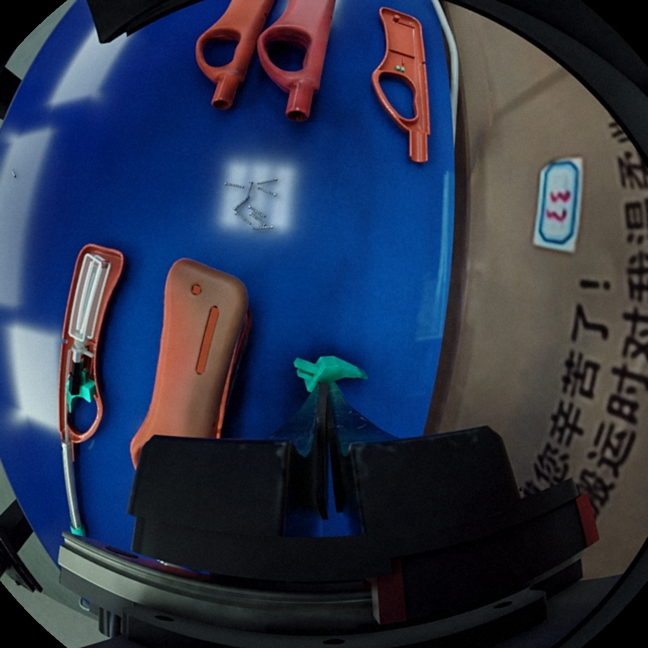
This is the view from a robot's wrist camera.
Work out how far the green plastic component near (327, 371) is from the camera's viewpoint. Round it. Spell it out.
Six inches.
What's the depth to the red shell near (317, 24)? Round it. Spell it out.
Four inches.
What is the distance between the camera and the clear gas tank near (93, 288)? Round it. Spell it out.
Five inches.
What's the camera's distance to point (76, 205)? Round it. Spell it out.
Five inches.
